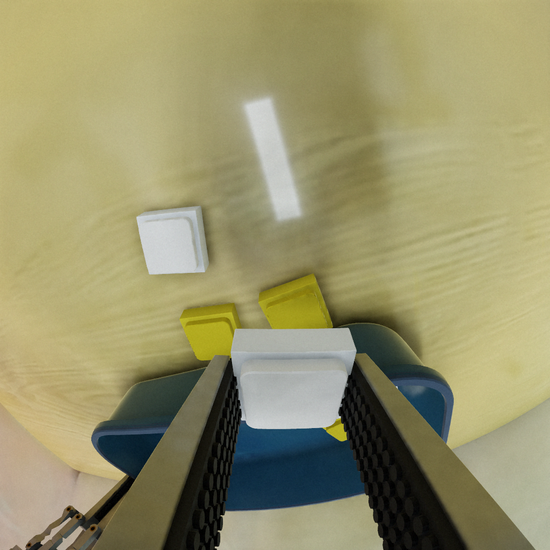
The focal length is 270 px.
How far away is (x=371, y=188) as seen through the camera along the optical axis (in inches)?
4.79

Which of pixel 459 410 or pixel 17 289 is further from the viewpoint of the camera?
pixel 459 410

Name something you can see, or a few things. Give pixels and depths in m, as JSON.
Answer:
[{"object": "white brick", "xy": [303, 359], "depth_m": 0.065}]

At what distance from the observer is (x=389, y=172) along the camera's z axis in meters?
0.118

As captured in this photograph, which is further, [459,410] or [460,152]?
[459,410]

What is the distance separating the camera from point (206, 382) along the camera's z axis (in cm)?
6.0

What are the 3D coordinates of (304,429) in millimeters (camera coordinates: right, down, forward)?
(25, 132, 207)

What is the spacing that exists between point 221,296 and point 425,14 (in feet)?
0.627

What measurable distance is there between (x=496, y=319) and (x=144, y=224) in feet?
0.792

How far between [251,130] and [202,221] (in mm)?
49

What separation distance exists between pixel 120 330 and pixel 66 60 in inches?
6.80

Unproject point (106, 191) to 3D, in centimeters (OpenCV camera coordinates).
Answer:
(-8.9, -4.4, 12.1)

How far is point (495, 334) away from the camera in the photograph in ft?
0.547

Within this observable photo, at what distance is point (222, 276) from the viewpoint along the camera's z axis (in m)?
0.144

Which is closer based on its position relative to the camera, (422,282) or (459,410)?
(422,282)

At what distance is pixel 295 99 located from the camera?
0.104 meters

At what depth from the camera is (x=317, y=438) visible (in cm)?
21.4

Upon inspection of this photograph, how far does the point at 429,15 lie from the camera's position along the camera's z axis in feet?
0.252
